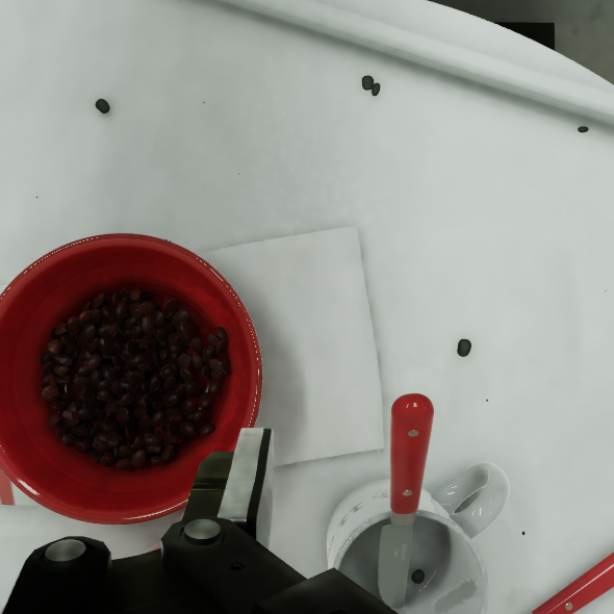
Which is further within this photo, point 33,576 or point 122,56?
point 122,56

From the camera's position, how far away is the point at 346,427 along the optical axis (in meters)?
0.465

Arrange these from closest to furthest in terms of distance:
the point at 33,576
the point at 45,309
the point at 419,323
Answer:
the point at 33,576 → the point at 45,309 → the point at 419,323

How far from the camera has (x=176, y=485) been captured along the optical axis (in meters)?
0.423

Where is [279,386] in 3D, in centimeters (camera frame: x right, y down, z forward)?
(-1.8, 5.1, 46.7)

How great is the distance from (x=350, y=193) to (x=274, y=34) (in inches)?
4.62

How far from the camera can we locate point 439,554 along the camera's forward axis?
1.502ft

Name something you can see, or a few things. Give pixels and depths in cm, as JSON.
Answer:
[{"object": "knife", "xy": [408, 461], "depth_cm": 32.1}, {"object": "dark beans", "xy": [143, 387], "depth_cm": 45.0}]

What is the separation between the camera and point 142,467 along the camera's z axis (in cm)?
45.5

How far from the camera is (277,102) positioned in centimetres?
48.4

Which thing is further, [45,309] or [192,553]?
[45,309]

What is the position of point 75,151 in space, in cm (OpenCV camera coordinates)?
(-15.2, -10.2, 48.3)

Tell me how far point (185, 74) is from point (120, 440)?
24.2 cm

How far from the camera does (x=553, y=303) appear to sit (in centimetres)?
47.4

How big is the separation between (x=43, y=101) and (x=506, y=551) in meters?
0.419

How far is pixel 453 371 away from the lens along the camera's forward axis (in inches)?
18.57

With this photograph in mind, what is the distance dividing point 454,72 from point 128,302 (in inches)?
10.07

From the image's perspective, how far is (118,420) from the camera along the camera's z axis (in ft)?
1.525
